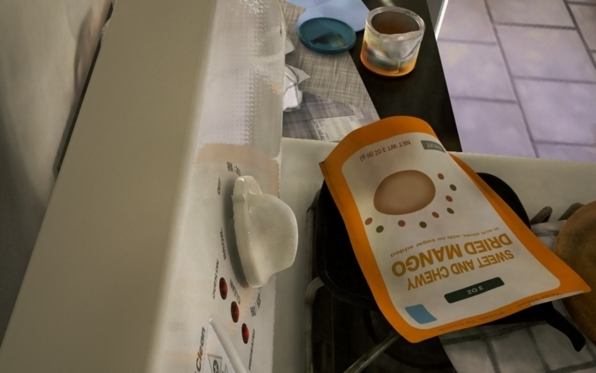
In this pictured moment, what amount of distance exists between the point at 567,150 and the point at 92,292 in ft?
6.775

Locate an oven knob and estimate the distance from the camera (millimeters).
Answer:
[261, 218], 337 millimeters

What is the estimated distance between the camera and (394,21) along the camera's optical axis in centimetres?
109.5

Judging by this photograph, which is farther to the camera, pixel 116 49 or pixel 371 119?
pixel 371 119

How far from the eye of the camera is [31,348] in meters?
0.246

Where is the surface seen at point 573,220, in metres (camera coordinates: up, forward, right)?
(-0.027, 0.605, 0.224)

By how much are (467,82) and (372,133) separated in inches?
71.19

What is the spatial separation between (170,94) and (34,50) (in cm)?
53.3

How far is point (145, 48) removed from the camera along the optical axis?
358mm

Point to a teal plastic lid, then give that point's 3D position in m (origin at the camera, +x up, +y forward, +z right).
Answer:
(339, 35), at (0.227, 1.122, 0.063)

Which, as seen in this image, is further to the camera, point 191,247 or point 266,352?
point 266,352

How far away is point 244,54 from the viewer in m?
0.424

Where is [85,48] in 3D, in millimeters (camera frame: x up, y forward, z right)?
(192, 1035, -296)

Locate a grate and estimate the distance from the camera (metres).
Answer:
(308, 341), 0.555 metres

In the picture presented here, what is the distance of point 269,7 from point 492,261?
24.5cm

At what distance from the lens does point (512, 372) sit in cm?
51.3

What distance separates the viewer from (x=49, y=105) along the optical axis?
0.869 metres

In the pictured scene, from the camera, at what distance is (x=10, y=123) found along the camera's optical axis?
73.3cm

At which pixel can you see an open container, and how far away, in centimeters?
(394, 53), 103.6 centimeters

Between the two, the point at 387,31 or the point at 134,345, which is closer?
the point at 134,345

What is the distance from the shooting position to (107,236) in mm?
273
